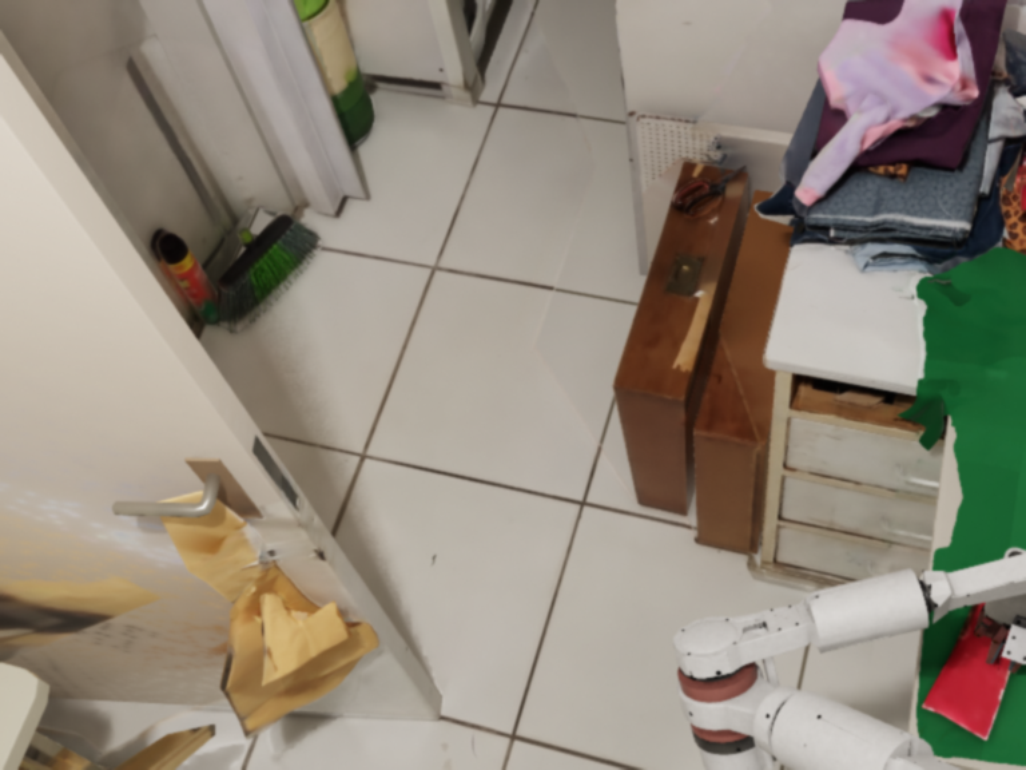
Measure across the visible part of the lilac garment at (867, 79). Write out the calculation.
True size ≈ 14.2 cm
Opposite edges: (837, 32), (898, 128)
Size in pixels = √((898 − 837)² + (128 − 32)²) = 114 px
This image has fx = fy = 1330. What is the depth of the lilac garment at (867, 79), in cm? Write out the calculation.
Distance from the camera = focal length × true size / size in pixels = 1330 × 14.2 / 114 = 165.7 cm
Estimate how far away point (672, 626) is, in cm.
240.0
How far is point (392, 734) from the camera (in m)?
2.37
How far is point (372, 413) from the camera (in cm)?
269.4
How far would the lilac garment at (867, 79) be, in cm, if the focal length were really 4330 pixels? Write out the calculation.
Distance from the camera = focal length × true size / size in pixels = 4330 × 14.2 / 114 = 539.4 cm
